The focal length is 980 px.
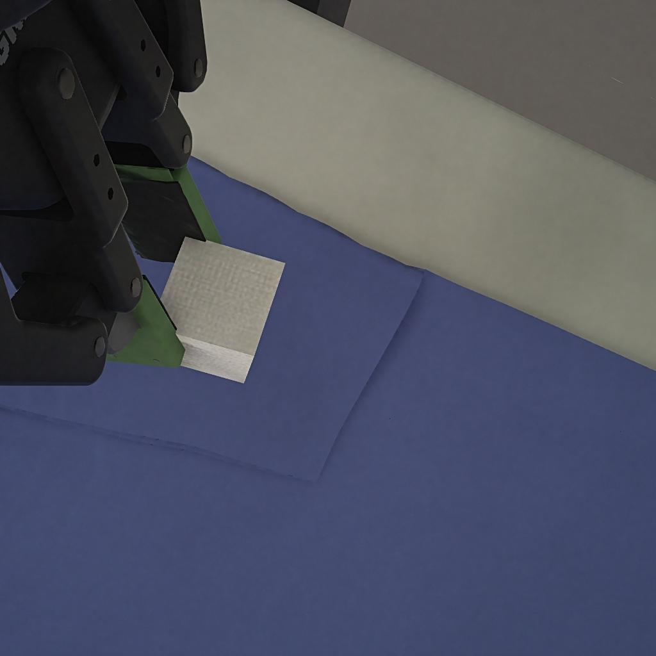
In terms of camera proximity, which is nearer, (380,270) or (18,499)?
(18,499)

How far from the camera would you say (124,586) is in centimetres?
34.3

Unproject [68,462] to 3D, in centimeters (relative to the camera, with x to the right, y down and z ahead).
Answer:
(-9.4, 4.9, 35.6)

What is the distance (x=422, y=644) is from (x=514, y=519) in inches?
2.43

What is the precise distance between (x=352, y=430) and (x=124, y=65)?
215 millimetres

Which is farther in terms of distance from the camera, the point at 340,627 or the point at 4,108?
the point at 340,627

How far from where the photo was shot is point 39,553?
0.342 meters

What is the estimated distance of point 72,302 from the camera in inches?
8.10

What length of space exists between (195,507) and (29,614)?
67mm

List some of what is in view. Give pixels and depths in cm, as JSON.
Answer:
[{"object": "small white block", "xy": [208, 275], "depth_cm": 25.8}]

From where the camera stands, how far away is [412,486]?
14.87 inches

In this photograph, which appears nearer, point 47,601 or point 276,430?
point 47,601

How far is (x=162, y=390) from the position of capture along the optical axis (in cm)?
37.4

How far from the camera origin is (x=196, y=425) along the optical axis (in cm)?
37.0

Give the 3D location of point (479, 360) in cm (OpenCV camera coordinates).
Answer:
(6.3, 1.4, 40.7)

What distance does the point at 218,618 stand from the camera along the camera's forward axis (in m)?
0.344

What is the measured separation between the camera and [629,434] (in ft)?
1.332

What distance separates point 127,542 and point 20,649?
0.049m
